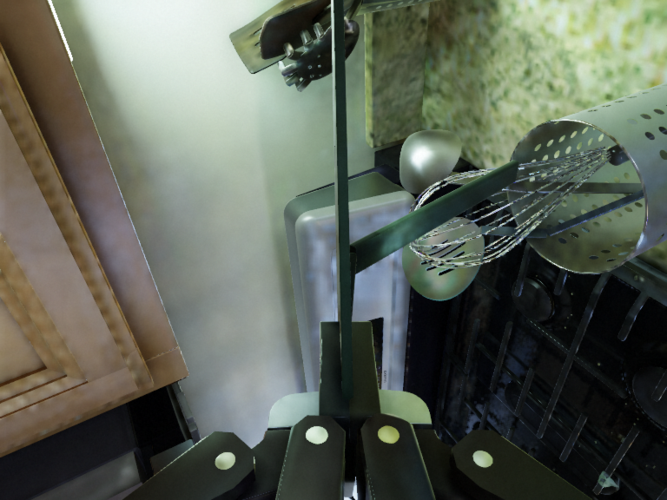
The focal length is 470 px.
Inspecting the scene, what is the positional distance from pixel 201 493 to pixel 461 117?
0.683 m

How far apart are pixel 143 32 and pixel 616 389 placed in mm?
699

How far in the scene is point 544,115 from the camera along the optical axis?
0.563 metres

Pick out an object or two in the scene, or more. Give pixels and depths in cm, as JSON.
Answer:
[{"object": "steel ladle", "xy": [435, 151], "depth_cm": 41.7}, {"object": "green slotted turner", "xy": [423, 216], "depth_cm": 26.8}, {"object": "stove grate", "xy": [635, 277], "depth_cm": 50.6}, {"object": "silver wire whisk", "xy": [616, 155], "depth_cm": 38.2}, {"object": "black kitchen utensil", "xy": [307, 62], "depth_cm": 50.1}]

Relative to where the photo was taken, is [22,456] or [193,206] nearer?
[22,456]

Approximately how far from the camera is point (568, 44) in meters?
0.508

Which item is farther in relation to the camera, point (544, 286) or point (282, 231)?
point (282, 231)

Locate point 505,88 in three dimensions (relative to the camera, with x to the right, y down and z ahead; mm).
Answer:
(220, -208, 602)

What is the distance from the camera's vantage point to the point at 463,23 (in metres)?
0.626

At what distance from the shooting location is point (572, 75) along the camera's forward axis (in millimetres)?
515

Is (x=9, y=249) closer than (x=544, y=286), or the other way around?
(x=9, y=249)

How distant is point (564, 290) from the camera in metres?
0.661

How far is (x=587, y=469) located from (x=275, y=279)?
57.5cm

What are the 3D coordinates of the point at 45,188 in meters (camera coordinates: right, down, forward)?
(-0.159, -0.034, 0.258)

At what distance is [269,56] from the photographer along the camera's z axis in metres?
0.520

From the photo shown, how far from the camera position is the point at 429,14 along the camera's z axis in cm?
67.6

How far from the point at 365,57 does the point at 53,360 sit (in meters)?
0.561

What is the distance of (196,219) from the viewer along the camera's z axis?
0.688m
